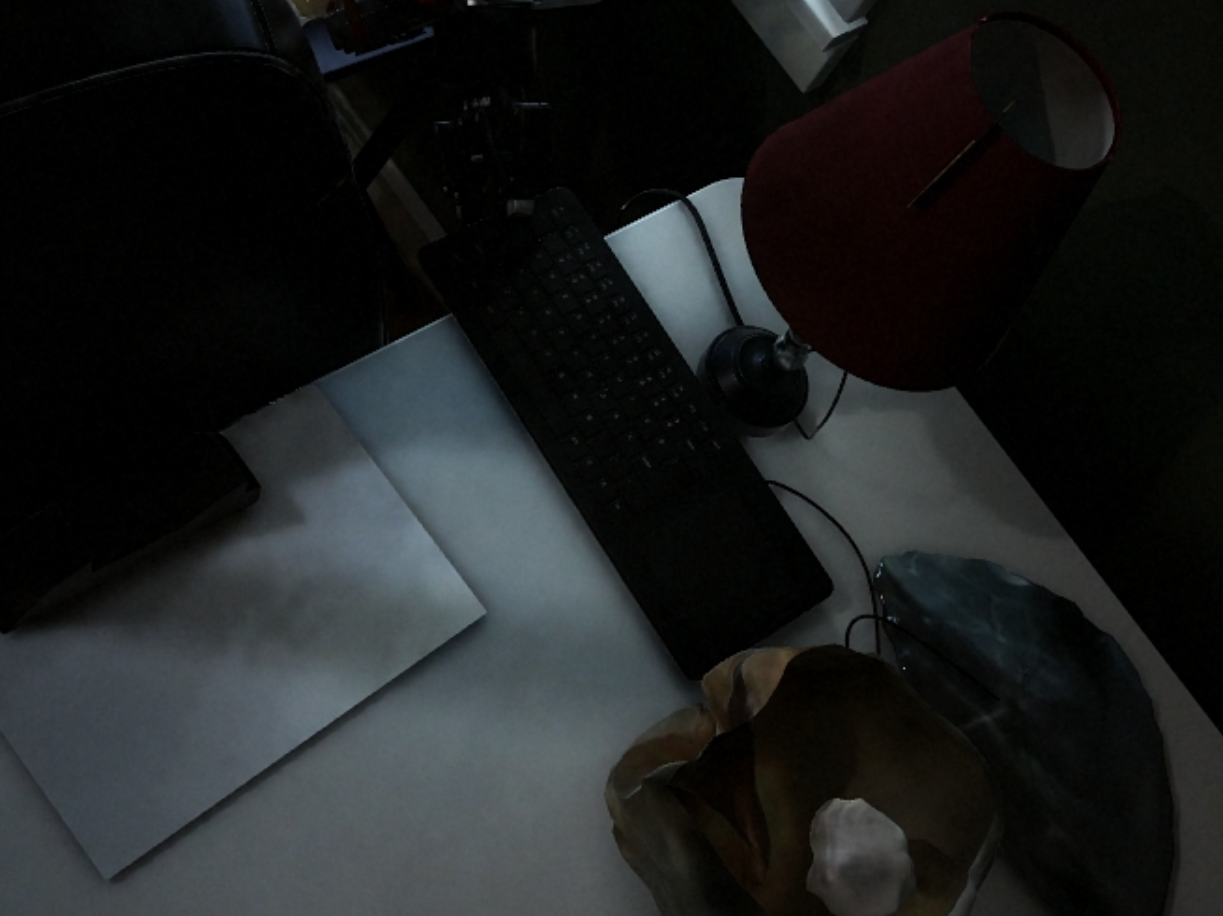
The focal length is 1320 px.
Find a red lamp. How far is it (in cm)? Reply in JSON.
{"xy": [917, 273], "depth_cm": 75.5}
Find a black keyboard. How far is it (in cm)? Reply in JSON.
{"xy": [612, 374], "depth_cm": 97.1}
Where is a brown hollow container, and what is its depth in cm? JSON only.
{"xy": [857, 845], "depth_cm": 77.4}
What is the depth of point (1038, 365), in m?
1.092
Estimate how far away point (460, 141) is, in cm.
98.5
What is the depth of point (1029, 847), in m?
0.950
